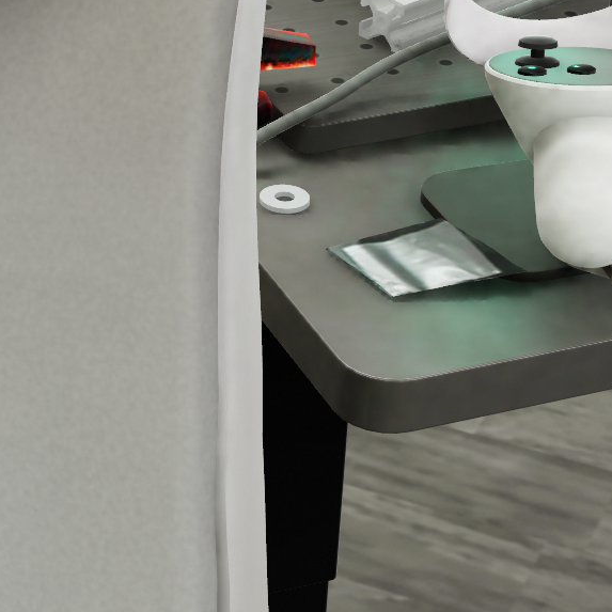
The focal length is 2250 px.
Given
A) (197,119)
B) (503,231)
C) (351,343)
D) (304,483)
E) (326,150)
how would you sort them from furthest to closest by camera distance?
(304,483), (326,150), (503,231), (351,343), (197,119)

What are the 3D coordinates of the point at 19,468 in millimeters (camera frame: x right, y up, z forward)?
(-68, -38, 534)

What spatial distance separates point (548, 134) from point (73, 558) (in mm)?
296

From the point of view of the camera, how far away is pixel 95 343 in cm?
52.1

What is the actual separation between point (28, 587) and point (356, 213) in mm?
338

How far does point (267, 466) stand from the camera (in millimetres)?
1125

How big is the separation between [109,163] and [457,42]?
0.957ft

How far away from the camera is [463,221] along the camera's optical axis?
32.91 inches

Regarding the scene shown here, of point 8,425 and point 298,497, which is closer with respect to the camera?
point 8,425

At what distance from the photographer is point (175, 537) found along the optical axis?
51.8 centimetres

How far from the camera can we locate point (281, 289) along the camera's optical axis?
79.7 centimetres

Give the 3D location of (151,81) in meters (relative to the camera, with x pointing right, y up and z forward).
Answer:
(-0.035, 0.051, 0.512)

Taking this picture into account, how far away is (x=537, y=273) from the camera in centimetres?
80.8

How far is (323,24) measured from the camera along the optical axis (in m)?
0.96

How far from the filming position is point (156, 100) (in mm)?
512

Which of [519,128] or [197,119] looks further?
[519,128]

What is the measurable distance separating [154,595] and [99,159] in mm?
102

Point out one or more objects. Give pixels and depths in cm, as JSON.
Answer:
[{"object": "small silvery packet", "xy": [440, 246], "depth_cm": 81.8}, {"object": "washer", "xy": [298, 194], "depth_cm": 85.2}, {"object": "controller", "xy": [559, 88], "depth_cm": 75.6}]
